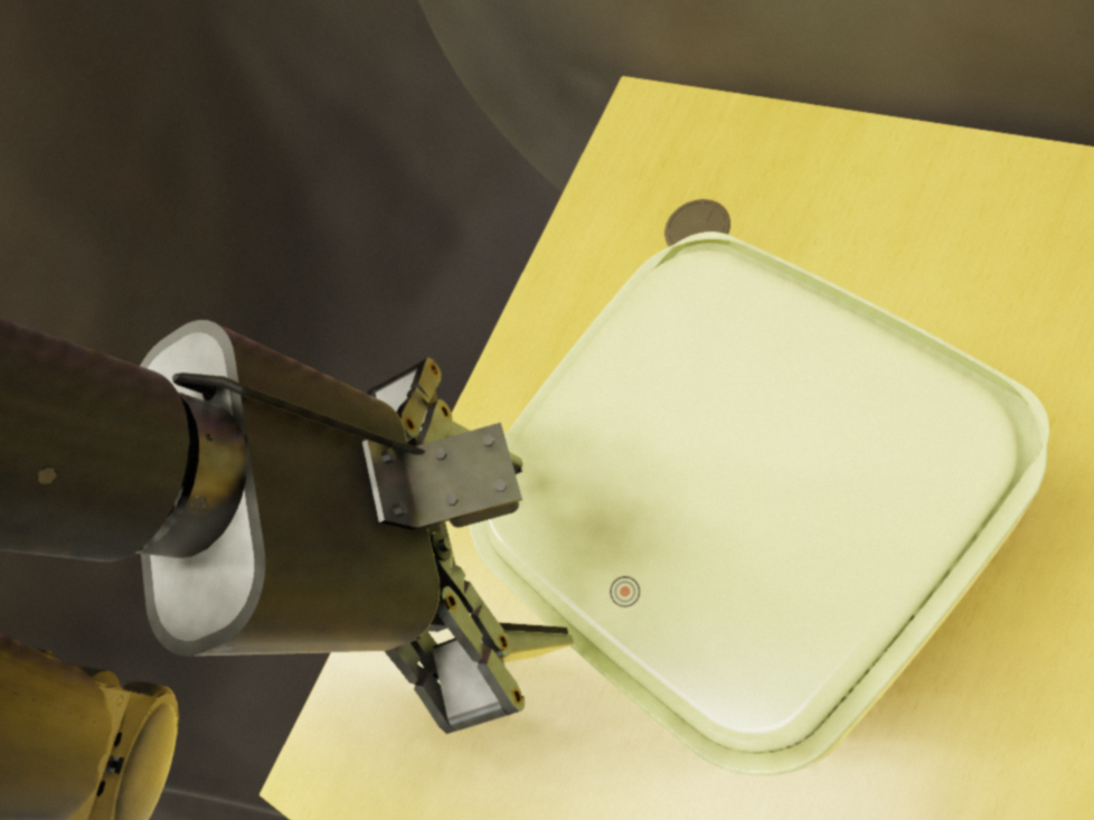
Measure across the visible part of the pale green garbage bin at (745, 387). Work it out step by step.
Actual size: about 22.0 cm
Edge pixels: (604, 676), (894, 314)
Size in pixels = sqrt((894 - 604)^2 + (676 - 314)^2) = 464 px
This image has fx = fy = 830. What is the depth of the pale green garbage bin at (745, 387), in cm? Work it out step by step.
Distance from the camera = focal length * actual size / size in pixels = 830 * 22.0 / 464 = 39.4 cm
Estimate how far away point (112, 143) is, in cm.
70.8
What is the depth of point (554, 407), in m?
0.431
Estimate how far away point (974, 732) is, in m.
0.566
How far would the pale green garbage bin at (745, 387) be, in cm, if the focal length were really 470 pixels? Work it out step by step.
Distance from the camera = focal length * actual size / size in pixels = 470 * 22.0 / 464 = 22.3 cm
